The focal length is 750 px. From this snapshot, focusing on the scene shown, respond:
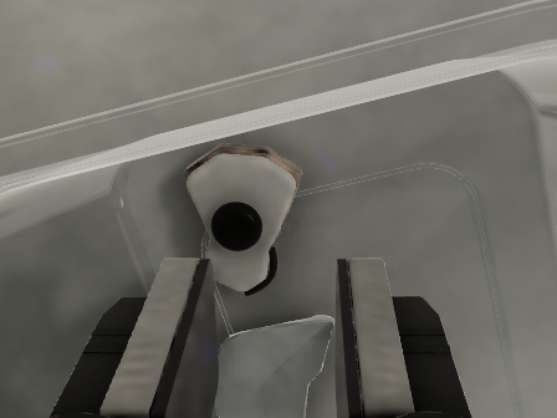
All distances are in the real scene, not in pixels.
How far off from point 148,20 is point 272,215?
0.042m

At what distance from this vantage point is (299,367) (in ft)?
0.500

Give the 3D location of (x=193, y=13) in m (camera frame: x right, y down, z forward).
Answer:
(-0.015, -0.035, 0.136)

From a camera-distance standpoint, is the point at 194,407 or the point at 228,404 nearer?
the point at 194,407

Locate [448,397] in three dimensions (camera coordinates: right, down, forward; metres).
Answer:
(0.019, 0.021, 0.082)

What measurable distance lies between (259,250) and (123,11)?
0.165 ft

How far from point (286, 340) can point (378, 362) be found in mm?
70

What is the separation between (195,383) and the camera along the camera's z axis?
0.309 ft

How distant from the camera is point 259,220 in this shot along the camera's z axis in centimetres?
13.8

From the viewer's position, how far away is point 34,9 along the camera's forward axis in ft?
0.456

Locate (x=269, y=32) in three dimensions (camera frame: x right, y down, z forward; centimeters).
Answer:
(-0.2, -3.2, 13.6)

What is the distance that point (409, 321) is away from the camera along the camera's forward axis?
96 millimetres

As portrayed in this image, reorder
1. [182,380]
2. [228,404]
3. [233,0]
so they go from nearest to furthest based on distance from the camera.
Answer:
1. [182,380]
2. [233,0]
3. [228,404]

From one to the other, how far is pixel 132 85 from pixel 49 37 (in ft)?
0.056

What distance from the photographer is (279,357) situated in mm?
152

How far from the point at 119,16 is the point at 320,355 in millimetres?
75

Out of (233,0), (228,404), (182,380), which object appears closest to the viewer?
(182,380)

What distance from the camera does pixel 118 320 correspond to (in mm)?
98

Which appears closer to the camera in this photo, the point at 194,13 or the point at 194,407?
the point at 194,407

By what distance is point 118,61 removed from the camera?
5.55 inches

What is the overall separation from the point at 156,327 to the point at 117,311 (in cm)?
1.3

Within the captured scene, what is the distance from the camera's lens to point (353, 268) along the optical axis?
0.103 m
